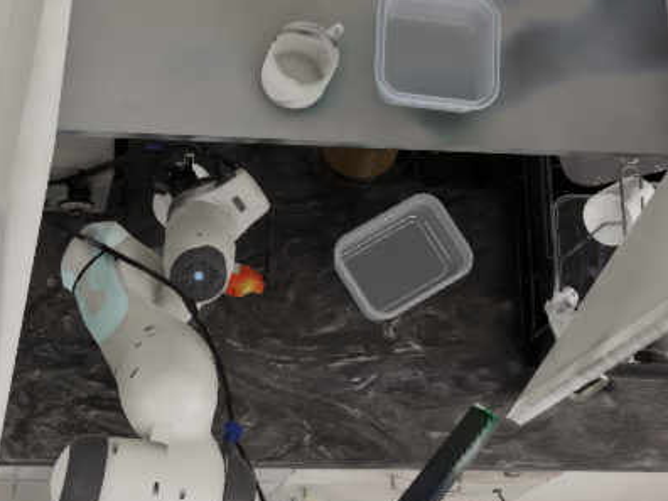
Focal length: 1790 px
Query: Of the surface at x=274, y=390 and the white cup at x=296, y=66, which one is farther from the camera?
Result: the surface at x=274, y=390
Query: How far off is the surface at x=614, y=351 from whoever took this picture?
Result: 1.76 metres
Query: Checking: how far is the surface at x=498, y=468 from my camera right now?
Result: 2.55 metres
Query: Is the gap between the camera and the surface at x=46, y=292 smaller than 6 metres?
Result: yep
